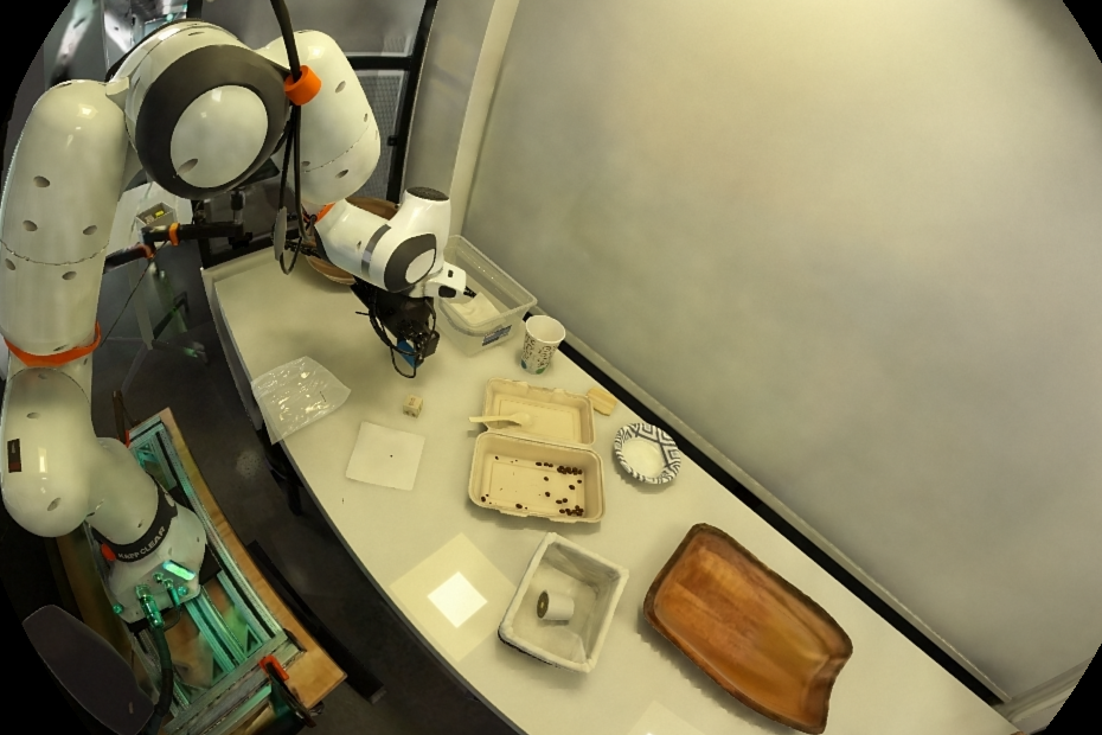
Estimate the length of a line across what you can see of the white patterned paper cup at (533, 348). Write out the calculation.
Real size ≈ 13.0 cm
Endpoints: (522, 367), (552, 318)
Apparent size = √((552 − 522)² + (367 − 318)²) = 57 px
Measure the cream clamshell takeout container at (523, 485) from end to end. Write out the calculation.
Real size ≈ 24.4 cm
Endpoints: (475, 441), (602, 461)
Apparent size = √((602 − 475)² + (461 − 441)²) = 129 px
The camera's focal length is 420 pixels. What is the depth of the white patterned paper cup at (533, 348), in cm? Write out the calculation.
Distance from the camera = focal length × real size / apparent size = 420 × 13.0 / 57 = 95.8 cm
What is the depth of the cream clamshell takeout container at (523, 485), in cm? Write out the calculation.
Distance from the camera = focal length × real size / apparent size = 420 × 24.4 / 129 = 79.4 cm
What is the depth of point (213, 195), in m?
0.19
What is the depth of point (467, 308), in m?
1.04
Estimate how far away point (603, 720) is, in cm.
46.0
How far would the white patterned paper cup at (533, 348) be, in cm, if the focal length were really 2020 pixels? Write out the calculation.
Distance from the camera = focal length × real size / apparent size = 2020 × 13.0 / 57 = 460.7 cm
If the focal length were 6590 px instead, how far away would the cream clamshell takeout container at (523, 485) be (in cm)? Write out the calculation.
Distance from the camera = focal length × real size / apparent size = 6590 × 24.4 / 129 = 1246.5 cm
